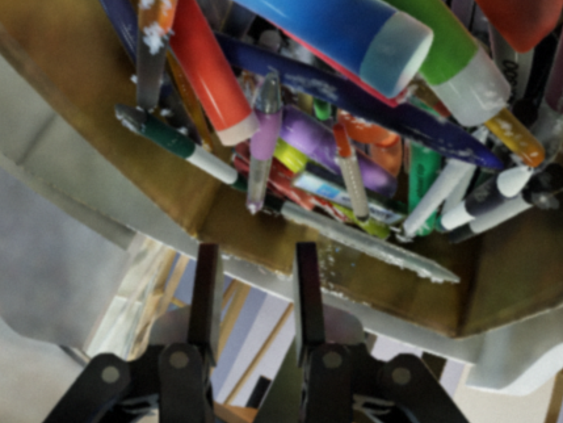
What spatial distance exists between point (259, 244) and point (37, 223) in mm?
154

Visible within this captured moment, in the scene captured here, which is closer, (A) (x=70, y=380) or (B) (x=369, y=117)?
(B) (x=369, y=117)

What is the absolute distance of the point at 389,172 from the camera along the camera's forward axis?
0.199m

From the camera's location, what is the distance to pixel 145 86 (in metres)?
0.133

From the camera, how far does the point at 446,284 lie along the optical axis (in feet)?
0.711

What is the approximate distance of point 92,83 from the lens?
0.144m

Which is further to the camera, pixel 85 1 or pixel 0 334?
pixel 0 334

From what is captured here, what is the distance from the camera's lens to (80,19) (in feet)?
0.407

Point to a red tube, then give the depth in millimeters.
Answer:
(200, 58), 117 millimeters

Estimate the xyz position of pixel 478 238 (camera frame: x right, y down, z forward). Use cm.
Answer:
(12.6, 1.9, 21.8)

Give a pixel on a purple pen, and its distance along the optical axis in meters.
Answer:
(265, 146), 0.155 meters

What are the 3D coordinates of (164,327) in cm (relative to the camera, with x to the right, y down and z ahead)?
(-3.5, 3.5, 10.5)

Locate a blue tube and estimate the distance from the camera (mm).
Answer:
[328, 1], 59 mm

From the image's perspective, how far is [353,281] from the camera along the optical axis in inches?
9.18

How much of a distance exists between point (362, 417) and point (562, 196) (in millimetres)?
1476

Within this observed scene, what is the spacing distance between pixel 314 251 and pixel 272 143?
0.054m

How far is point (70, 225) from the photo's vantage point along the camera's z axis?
24.4 centimetres

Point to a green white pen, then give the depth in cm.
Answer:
(142, 120), 15.7 cm

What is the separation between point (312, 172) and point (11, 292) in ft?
0.707

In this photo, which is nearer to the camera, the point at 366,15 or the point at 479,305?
the point at 366,15

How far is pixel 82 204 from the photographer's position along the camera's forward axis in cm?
35.7
